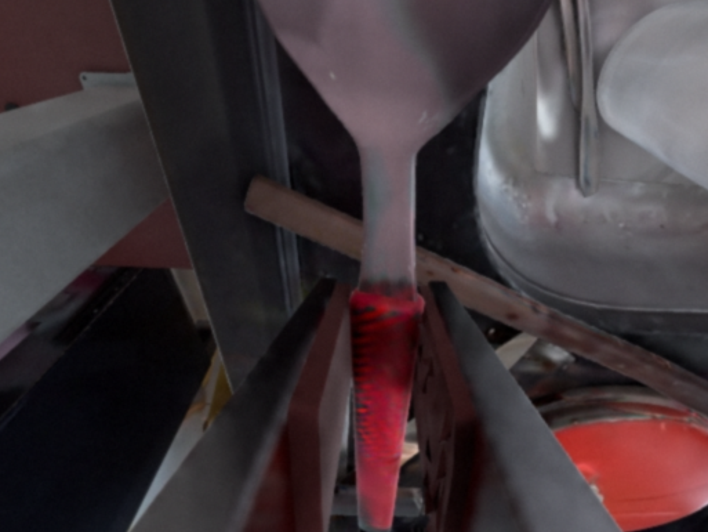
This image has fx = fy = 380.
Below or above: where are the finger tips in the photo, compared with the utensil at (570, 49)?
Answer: below
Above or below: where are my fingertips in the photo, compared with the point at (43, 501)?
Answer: above
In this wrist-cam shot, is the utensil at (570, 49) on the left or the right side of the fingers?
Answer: right
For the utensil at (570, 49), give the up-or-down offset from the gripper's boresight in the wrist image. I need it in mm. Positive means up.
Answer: 94
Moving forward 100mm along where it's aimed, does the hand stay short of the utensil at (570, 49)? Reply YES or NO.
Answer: YES
